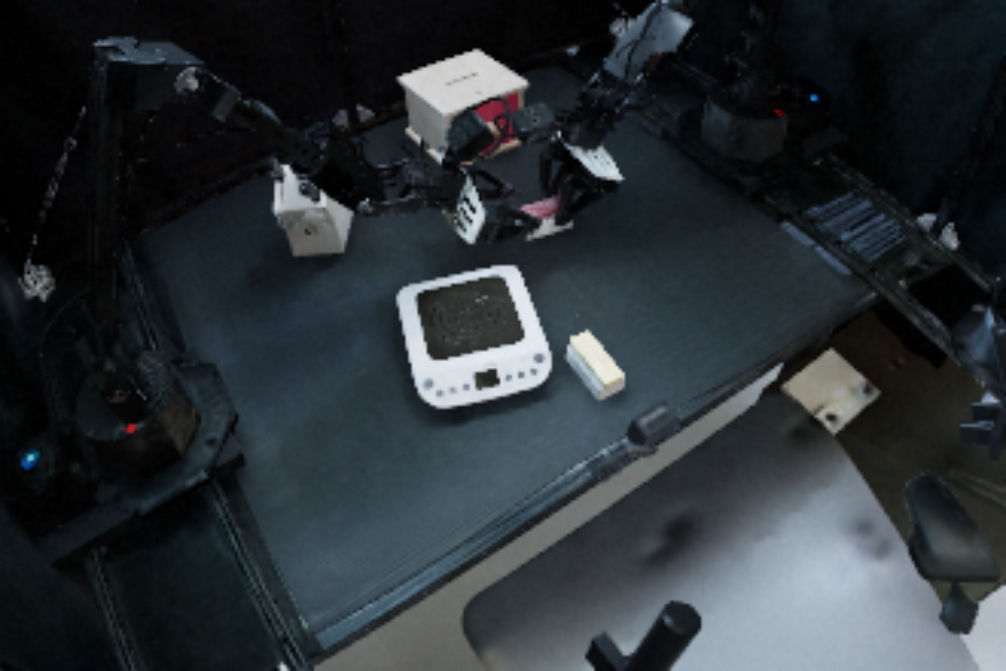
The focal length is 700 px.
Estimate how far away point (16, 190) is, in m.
0.785
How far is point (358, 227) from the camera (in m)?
0.960
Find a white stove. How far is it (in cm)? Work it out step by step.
Position in the image: (483, 337)
Endpoints: (408, 351), (539, 322)
Size in the image = sqrt((539 - 408)**2 + (351 - 322)**2) = 134 px
Real size ~ 15.4 cm
Distance = focal length * real size / size in the image = 700 * 15.4 / 134 = 80.4 cm
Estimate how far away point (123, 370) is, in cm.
58.6
